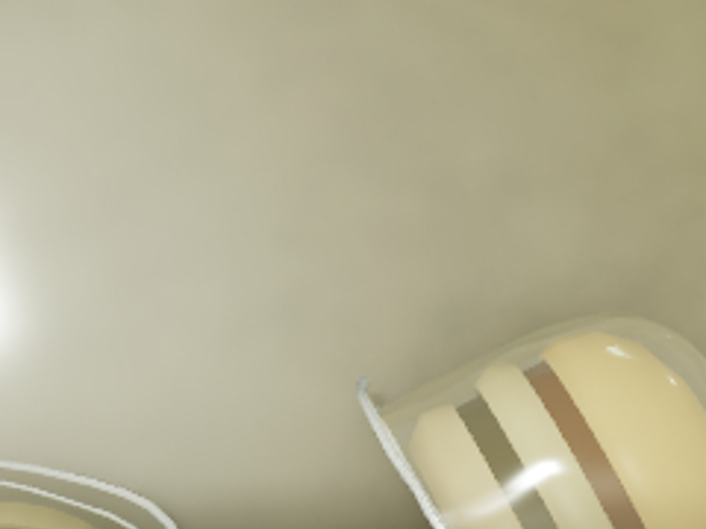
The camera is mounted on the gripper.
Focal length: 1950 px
| depth order the wrapped food at (683,521) vs the spot at pixel (48,186) - farther | The spot at pixel (48,186) |
| the spot at pixel (239,174) range from camera | 19.4 centimeters |
| distance camera to the spot at pixel (636,227) | 19.6 centimeters |
| point-to-point distance the wrapped food at (683,521)–the spot at pixel (636,227) | 4.2 centimeters |
